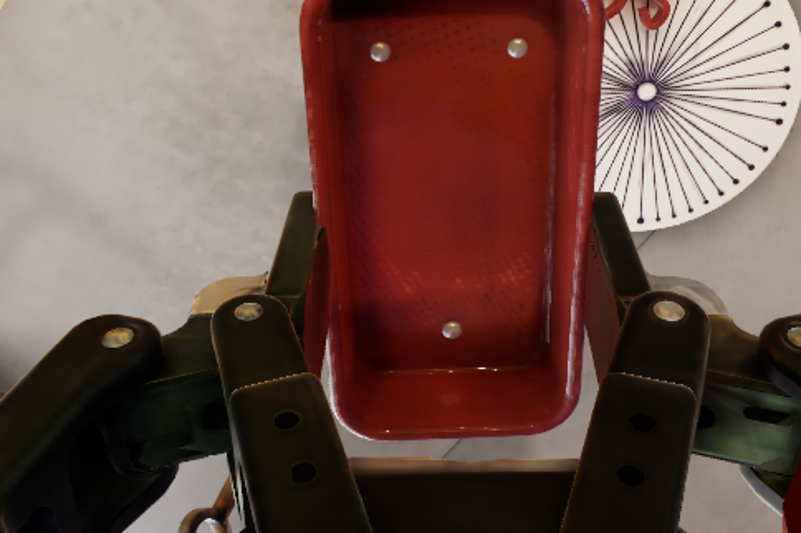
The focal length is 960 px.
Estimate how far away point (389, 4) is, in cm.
17.1
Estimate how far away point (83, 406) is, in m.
0.126
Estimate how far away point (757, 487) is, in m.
0.144
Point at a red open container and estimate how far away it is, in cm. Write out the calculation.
Pixel: (421, 128)
Edge pixels: (312, 200), (593, 193)
Size in pixels = sqrt((593 - 312)^2 + (200 - 193)^2) = 281 px
Real size: about 5.0 cm
Distance = focal length * real size / size in pixels = 960 * 5.0 / 281 = 17.1 cm
